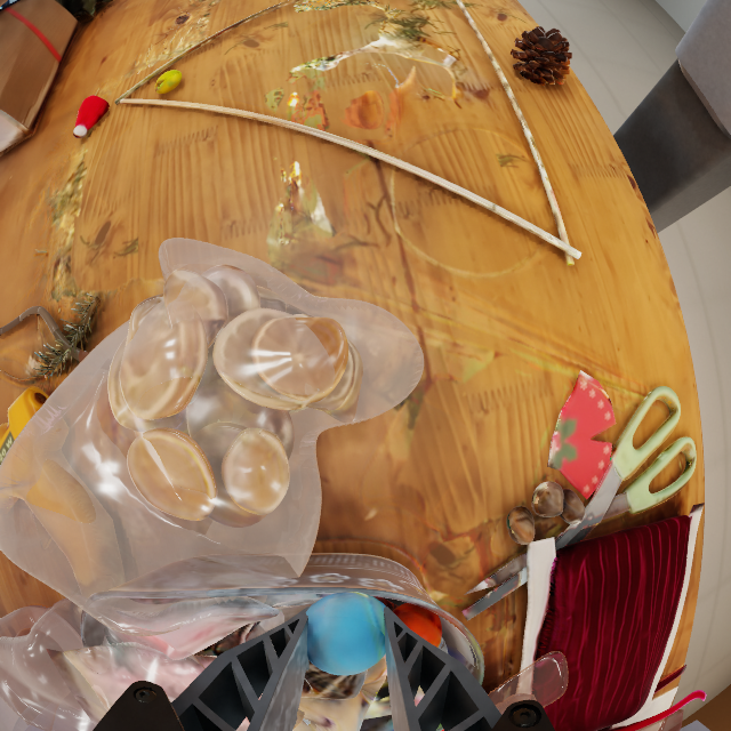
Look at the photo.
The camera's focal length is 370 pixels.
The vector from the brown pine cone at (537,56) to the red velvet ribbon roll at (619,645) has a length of 48.5 cm.
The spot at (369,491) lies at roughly 22.1 cm from the camera.
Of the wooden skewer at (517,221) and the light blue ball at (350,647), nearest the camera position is the light blue ball.
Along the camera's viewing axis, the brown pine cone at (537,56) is 22.3 cm out.
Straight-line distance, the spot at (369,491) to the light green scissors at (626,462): 18.2 cm.
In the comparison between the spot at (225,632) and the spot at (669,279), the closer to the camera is the spot at (225,632).
